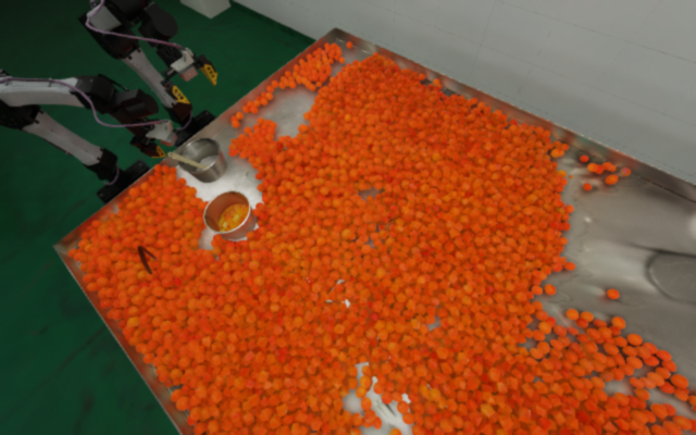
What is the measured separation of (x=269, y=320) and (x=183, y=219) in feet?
1.577

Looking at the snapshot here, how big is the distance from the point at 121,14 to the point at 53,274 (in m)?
2.047

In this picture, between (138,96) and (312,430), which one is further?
(138,96)

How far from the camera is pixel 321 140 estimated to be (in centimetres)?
106.8

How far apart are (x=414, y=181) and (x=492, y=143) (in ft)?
1.062

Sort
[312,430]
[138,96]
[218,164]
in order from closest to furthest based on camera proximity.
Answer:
[312,430], [138,96], [218,164]

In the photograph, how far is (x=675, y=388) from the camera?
70.3 cm

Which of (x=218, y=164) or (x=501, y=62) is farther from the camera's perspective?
(x=501, y=62)

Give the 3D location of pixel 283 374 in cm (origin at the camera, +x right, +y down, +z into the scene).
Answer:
(-17.1, 41.5, 76.5)

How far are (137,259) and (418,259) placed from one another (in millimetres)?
885

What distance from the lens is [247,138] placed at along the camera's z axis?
3.785 feet

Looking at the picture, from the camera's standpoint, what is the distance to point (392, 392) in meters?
0.754

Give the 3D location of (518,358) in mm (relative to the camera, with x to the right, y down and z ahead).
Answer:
(434, 359, 738)

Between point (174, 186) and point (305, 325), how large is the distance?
72.0cm

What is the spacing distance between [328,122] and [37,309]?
222.3 cm

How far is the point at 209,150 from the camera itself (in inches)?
44.85

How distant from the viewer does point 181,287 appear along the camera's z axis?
0.890 meters

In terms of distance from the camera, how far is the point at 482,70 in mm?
1871

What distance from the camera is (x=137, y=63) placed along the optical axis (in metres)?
0.957

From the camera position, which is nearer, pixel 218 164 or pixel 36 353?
pixel 218 164

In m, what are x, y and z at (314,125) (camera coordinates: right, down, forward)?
(-0.130, -0.361, 1.137)

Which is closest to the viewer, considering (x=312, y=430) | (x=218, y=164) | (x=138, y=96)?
(x=312, y=430)

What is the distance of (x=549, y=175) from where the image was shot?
3.125ft
